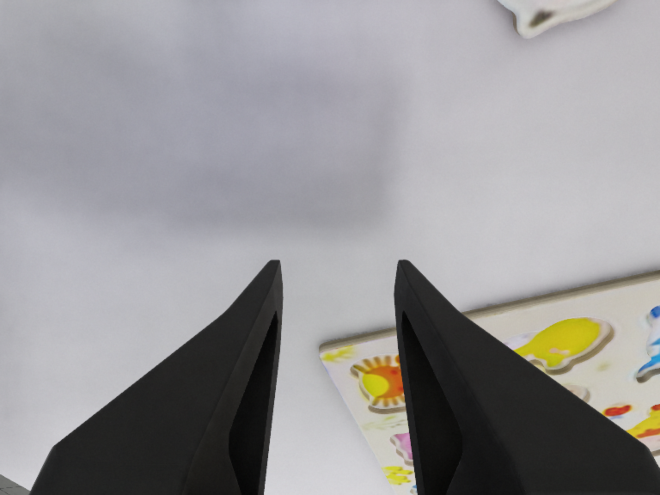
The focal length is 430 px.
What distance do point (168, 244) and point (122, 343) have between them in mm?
81

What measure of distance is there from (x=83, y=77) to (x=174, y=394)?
126 mm

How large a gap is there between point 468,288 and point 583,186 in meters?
0.066

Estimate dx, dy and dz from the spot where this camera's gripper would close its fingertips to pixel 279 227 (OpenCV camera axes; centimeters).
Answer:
(-2.4, -1.7, 5.6)

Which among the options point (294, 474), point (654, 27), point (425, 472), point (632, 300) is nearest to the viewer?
point (425, 472)

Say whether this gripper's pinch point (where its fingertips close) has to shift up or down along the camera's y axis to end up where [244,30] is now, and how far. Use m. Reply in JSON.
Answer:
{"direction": "up", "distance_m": 0.076}

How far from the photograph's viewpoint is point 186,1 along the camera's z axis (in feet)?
0.427

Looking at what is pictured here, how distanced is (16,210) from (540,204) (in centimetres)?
21.5

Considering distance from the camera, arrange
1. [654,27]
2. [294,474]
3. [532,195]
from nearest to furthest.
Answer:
[654,27] < [532,195] < [294,474]

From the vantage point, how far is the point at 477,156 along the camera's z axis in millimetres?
163

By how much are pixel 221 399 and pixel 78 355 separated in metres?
0.218

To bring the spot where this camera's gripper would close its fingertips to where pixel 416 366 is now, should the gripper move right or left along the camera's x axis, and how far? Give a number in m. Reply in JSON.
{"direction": "right", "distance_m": 0.020}

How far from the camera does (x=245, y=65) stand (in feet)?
0.466

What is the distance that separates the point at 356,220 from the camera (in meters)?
0.182

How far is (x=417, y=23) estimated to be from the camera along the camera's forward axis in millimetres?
134

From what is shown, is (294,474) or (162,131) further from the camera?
(294,474)

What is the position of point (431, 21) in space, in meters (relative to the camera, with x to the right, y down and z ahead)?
(0.031, -0.070, 0.133)

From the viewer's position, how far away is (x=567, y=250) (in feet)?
0.629

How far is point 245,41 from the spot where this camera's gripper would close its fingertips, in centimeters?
8.0

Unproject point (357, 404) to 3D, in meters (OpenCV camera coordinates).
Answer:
(0.016, 0.094, 0.260)

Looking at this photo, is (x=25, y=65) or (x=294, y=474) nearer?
(x=25, y=65)

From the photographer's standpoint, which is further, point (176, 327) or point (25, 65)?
point (176, 327)

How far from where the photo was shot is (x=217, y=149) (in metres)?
0.161

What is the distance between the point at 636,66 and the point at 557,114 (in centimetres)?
2.6

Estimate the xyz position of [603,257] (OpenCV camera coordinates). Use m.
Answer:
(0.122, 0.004, 0.194)

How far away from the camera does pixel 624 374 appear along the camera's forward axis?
0.240 m

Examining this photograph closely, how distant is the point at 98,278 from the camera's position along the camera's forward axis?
204mm
